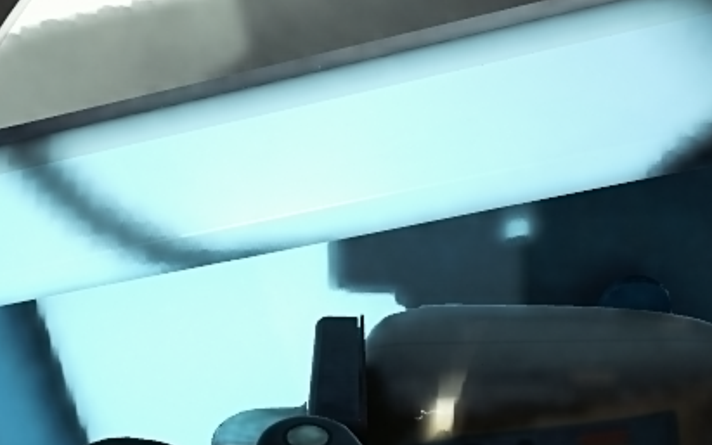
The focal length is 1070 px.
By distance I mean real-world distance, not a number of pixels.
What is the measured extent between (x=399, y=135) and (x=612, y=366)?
0.05m

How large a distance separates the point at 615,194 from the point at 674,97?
2.68 inches

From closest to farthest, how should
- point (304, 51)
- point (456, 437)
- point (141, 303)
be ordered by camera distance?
point (456, 437) → point (141, 303) → point (304, 51)

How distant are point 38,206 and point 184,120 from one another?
2.3 cm

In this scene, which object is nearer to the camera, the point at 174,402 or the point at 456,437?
the point at 456,437

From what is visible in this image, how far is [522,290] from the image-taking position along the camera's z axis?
205 mm

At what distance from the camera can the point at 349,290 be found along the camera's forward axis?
0.21 m

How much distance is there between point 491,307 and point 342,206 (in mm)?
50

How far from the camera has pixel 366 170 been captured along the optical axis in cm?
13.5

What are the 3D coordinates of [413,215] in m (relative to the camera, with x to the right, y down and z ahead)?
(0.007, -0.001, 0.136)

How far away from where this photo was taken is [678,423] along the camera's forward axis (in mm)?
155

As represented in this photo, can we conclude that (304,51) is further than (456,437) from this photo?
Yes

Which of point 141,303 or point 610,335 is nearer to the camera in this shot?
point 610,335

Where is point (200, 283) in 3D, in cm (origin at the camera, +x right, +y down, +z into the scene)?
(-3.1, 1.2, 20.9)

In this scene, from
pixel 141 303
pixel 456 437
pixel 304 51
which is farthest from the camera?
pixel 304 51

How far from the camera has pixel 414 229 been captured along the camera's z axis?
0.20m

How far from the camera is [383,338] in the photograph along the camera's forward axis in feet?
0.56

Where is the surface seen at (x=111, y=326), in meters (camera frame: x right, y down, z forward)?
(-0.049, 0.021, 0.214)

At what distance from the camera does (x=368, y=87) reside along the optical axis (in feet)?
0.44

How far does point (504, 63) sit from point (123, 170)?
50 mm

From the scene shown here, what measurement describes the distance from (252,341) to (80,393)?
39 millimetres

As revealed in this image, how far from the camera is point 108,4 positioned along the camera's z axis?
0.23 meters

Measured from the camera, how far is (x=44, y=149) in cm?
14.0
